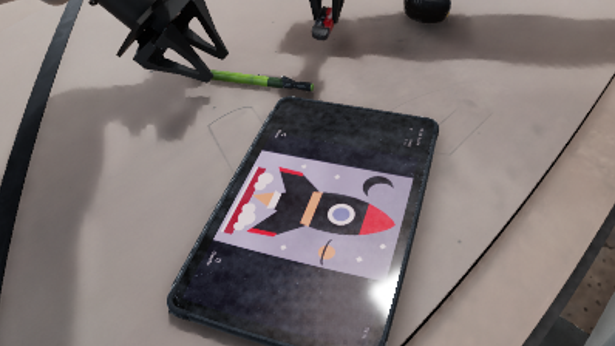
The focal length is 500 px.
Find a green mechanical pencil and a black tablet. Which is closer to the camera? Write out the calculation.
Green mechanical pencil: pixel (238, 79), depth ≈ 56.1 cm
Black tablet: pixel (359, 195), depth ≈ 42.1 cm
Comparison: 42.1 < 56.1
Closer: black tablet
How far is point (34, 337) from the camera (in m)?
0.343
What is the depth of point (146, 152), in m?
0.496
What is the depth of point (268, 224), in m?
0.404
